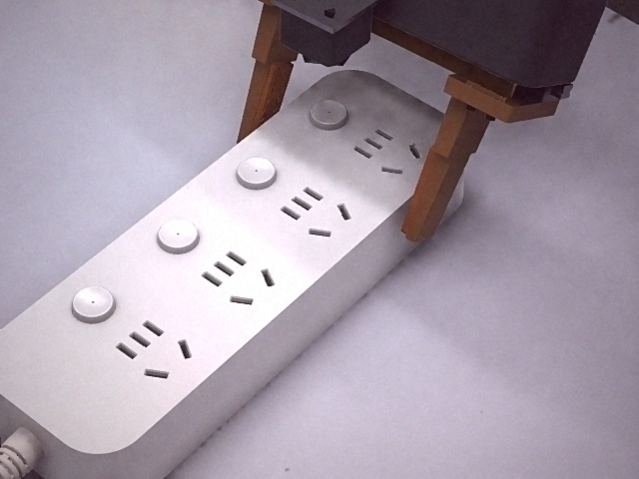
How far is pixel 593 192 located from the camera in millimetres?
621

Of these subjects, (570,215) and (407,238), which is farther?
(570,215)

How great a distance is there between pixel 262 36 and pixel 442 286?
11.6cm

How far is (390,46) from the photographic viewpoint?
2.229 ft

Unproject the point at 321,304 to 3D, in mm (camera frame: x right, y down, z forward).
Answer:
(1, 23, 558)

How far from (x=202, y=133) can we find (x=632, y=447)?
0.218m

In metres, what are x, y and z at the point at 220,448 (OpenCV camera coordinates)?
(-0.034, 0.071, 0.535)

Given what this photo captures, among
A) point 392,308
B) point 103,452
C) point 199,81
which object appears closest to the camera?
point 103,452

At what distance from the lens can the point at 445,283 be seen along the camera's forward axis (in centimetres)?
58.8

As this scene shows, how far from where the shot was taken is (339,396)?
55.1 centimetres

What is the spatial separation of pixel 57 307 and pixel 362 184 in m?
0.122

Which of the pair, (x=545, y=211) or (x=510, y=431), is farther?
(x=545, y=211)

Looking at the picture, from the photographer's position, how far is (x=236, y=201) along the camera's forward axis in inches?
22.53

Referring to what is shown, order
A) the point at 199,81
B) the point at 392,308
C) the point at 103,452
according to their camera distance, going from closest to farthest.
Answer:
the point at 103,452 → the point at 392,308 → the point at 199,81

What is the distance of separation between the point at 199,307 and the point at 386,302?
0.258 feet

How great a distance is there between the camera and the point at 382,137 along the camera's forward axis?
0.597 m

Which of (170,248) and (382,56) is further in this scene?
(382,56)

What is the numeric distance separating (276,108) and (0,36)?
0.145 meters

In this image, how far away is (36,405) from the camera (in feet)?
1.669

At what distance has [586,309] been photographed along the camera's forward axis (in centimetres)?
58.0

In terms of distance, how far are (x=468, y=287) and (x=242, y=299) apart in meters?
0.094

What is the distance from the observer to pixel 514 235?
605 millimetres

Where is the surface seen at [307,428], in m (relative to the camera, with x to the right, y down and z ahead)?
(-0.004, 0.065, 0.542)
